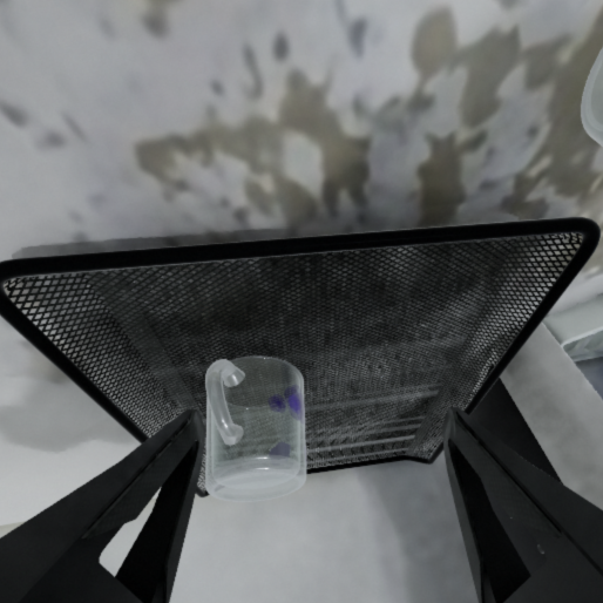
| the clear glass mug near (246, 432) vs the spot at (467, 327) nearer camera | the clear glass mug near (246, 432) |
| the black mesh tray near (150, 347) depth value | 20.9 centimetres |
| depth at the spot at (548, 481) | 6.8 centimetres |
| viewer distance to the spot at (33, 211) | 15.7 centimetres |
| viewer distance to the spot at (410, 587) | 29.3 centimetres |
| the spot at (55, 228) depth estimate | 16.2 centimetres |
